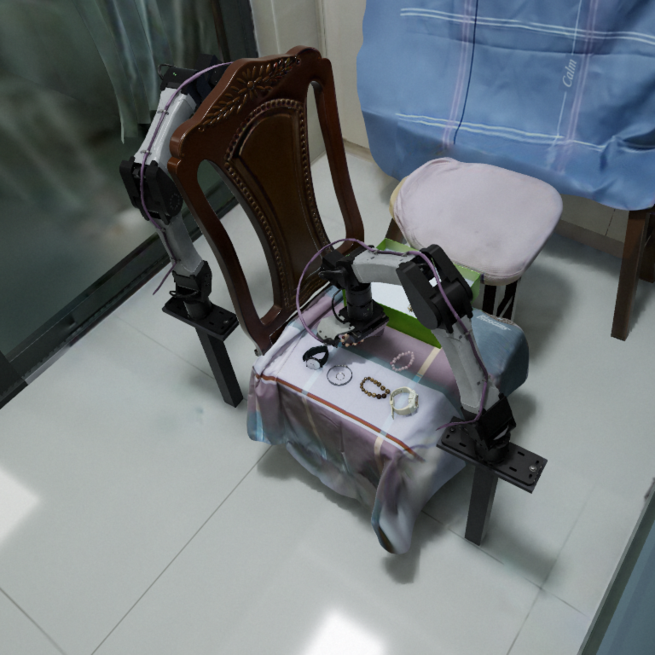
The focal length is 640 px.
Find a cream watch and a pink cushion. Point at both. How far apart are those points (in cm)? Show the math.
Cream watch: pixel (414, 397), depth ≈ 139.4 cm
Pink cushion: pixel (468, 206), depth ≈ 171.5 cm
Difference across the image ≈ 50.8 cm
Depth difference = 171.5 - 139.4 = 32.1 cm
Distance = √(difference across the image² + depth difference²) = √(50.8² + 32.1²) = 60.1 cm
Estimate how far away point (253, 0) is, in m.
2.137
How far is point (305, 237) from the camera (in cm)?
149.7
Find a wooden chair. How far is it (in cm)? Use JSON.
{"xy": [227, 130], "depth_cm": 122.1}
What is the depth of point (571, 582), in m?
1.577
